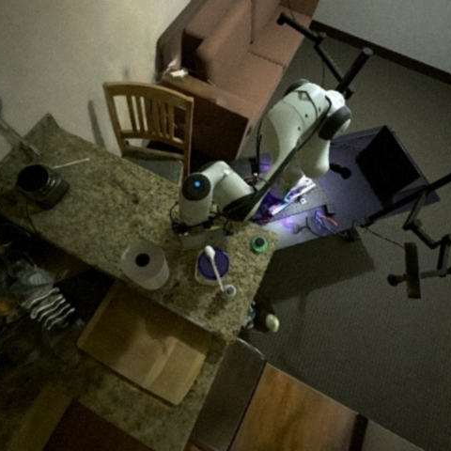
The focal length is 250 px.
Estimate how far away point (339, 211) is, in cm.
146.4
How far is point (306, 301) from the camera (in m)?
2.012
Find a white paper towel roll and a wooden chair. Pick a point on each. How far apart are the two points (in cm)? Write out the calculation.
White paper towel roll: pixel (144, 261), depth ~ 89.5 cm
Wooden chair: pixel (159, 163), depth ~ 161.3 cm
Offset in the image plane ~ 52.7 cm
Depth offset = 161.3 - 89.5 = 71.8 cm
Total distance = sqrt(offset in the image plane**2 + depth offset**2) = sqrt(52.7**2 + 71.8**2) = 89.1 cm
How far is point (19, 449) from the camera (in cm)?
115.3
